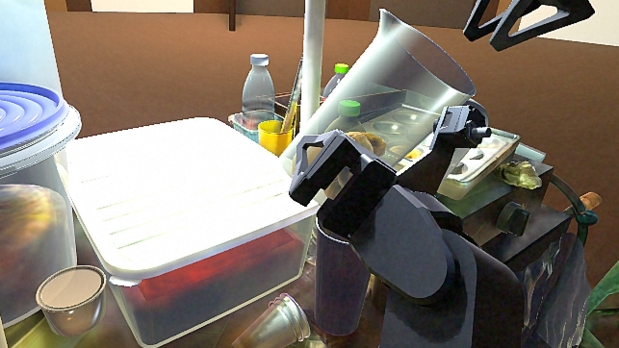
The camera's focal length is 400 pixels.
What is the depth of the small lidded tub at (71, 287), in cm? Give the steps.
Real size: about 8.6 cm
Opposite edges: (60, 270), (92, 328)
Size in pixels = sqrt((92 - 60)^2 + (328 - 270)^2) = 66 px
Distance = focal length * real size / size in pixels = 400 * 8.6 / 66 = 52.1 cm
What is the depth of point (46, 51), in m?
0.621
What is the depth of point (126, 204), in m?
0.509
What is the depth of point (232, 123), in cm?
77.5
